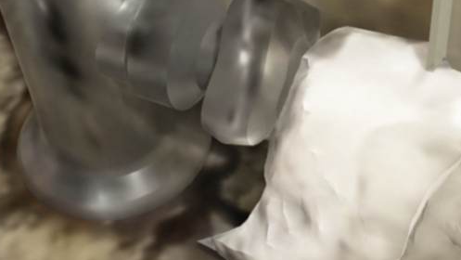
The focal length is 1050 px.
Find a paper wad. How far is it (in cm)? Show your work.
Location: (339, 146)
Edges: (276, 123), (423, 206)
Apparent size = sqrt((423 - 276)^2 + (206 - 123)^2) = 169 px
Physical size: about 3.6 cm
Depth = focal length * physical size / apparent size = 1050 * 3.6 / 169 = 22.4 cm
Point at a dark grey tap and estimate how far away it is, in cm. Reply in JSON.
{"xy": [150, 70], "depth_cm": 23.1}
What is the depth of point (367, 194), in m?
0.204
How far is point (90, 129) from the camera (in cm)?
25.6
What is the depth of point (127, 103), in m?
0.254
